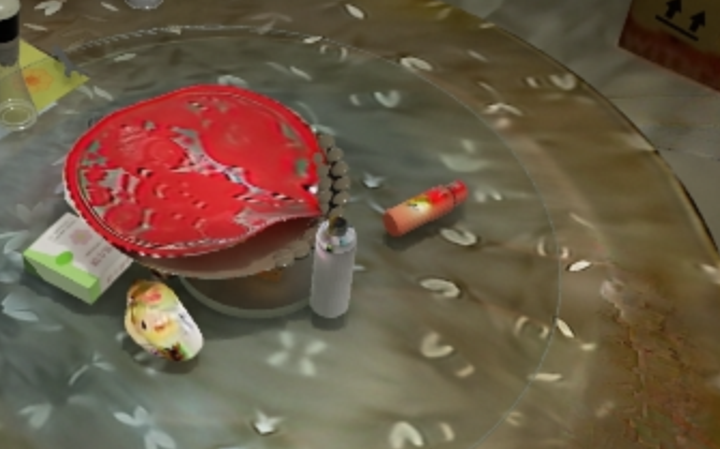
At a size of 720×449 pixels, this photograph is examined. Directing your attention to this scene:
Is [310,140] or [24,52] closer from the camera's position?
[310,140]

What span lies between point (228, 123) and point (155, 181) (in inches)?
5.62

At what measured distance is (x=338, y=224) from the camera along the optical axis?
132.0 cm

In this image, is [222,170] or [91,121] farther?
[91,121]

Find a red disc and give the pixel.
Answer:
[207, 190]

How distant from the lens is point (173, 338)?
1.34 meters

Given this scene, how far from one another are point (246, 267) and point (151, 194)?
154mm

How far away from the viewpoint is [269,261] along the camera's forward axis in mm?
1356

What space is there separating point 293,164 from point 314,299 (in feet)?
0.61

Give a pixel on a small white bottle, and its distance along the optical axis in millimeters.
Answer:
[334,280], 1360 millimeters

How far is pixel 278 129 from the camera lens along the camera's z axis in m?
1.50

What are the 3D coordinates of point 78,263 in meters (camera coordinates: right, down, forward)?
(-0.343, 0.048, 1.397)

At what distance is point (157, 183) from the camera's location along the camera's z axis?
4.629 feet

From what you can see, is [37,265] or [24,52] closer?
[37,265]

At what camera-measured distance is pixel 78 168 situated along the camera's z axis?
4.608 ft

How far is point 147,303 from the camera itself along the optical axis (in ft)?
4.49

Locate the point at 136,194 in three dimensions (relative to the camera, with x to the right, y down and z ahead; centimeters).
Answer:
(-27.0, -3.5, 139.1)

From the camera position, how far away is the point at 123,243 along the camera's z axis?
1.33m

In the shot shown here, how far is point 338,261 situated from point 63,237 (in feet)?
1.16
